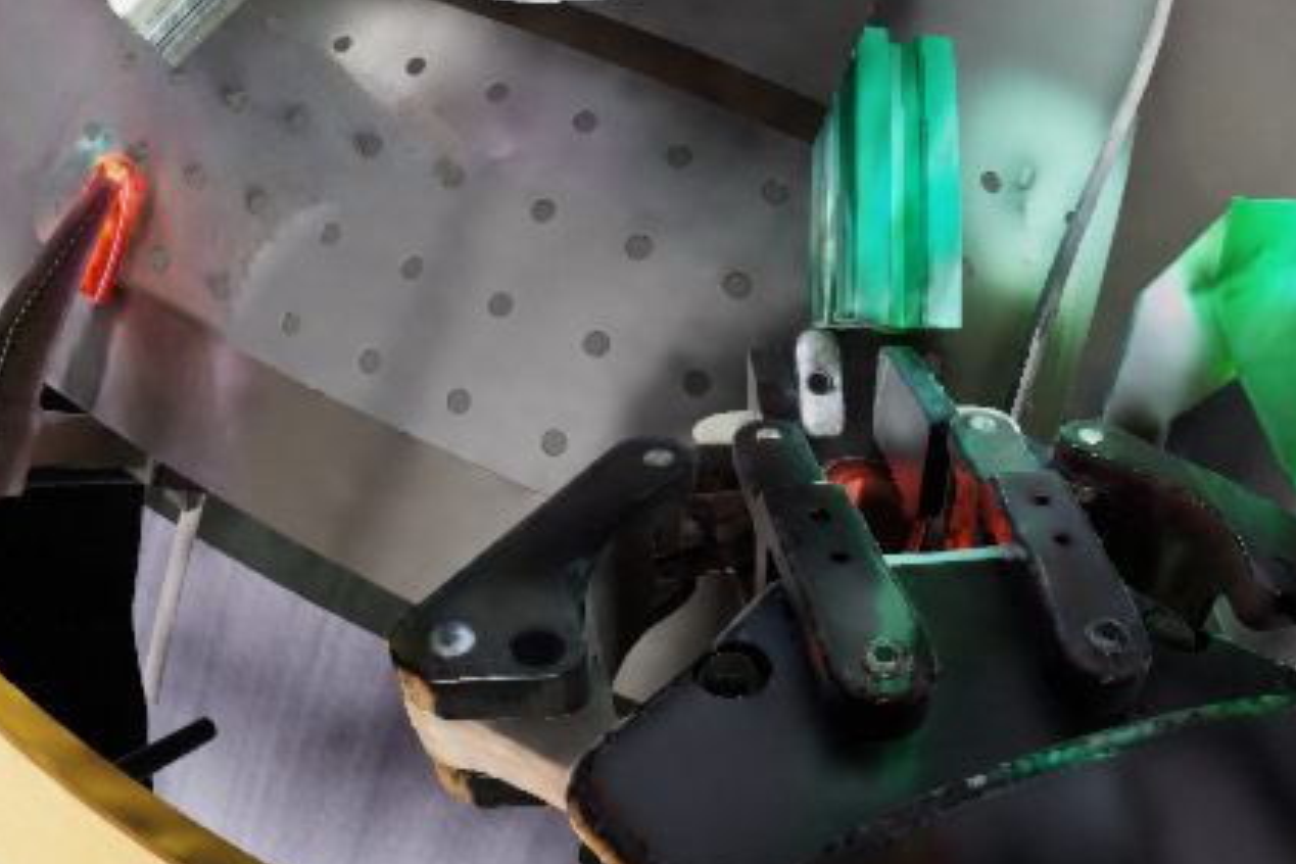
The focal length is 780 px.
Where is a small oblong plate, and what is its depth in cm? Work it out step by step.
Position in the image: (816, 344)
Edge pixels: (814, 327), (822, 437)
Span in the image = sqrt((822 - 814)^2 + (437 - 327)^2) = 110 px
Actual span: about 2.6 cm
Depth = focal length * actual span / span in the image = 780 * 2.6 / 110 = 18.4 cm
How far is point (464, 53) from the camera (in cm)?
19.7
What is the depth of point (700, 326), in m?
0.19
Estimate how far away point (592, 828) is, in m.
0.06
